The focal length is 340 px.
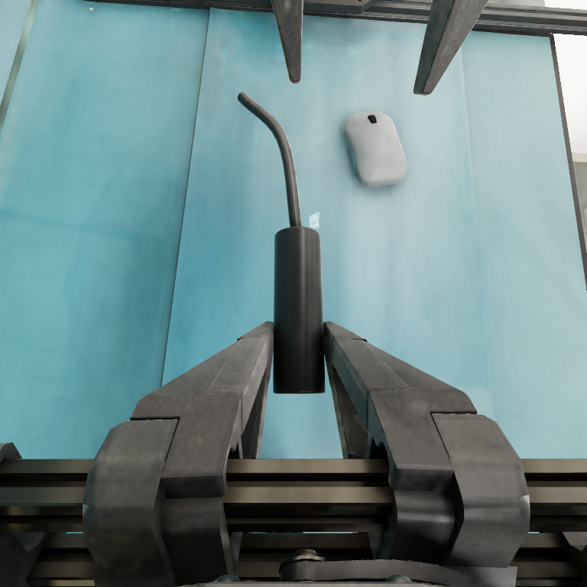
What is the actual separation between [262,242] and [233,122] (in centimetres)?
16.3

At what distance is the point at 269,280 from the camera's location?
1.230ft

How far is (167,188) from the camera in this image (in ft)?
1.31

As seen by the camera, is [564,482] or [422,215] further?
[422,215]

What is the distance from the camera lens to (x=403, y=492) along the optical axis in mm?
64

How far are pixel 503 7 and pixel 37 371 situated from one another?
2.337 ft

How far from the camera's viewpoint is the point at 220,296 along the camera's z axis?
0.37m

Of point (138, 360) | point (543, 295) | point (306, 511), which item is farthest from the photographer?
point (543, 295)

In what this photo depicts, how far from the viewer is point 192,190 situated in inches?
15.63

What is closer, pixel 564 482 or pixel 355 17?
pixel 564 482

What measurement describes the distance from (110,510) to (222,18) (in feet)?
1.88

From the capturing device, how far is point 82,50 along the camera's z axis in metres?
0.44

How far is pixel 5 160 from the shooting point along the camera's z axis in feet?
1.29

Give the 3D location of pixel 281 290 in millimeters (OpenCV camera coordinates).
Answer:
(-5, -1, 147)

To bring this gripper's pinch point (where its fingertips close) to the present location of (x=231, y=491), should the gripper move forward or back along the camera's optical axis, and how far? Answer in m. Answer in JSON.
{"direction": "back", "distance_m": 0.090}

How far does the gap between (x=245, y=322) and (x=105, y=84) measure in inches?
13.98

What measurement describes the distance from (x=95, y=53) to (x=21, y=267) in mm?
294

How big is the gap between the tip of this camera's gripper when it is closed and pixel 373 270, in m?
0.24

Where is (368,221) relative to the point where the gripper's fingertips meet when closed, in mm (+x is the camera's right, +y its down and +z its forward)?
(84, -99, 238)

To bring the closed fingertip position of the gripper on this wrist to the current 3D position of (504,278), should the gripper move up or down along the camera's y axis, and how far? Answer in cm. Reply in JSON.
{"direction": "up", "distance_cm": 3.2}

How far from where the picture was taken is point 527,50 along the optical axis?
0.46 meters

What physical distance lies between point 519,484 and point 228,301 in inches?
12.90

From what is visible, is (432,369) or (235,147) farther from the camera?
(235,147)

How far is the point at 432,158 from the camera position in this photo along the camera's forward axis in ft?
1.37

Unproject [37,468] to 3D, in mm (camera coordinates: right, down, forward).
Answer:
(-54, 37, 72)

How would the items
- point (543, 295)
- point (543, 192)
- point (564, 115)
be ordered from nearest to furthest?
point (543, 295)
point (543, 192)
point (564, 115)

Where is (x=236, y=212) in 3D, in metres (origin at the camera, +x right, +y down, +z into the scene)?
(-0.066, -0.094, 0.393)
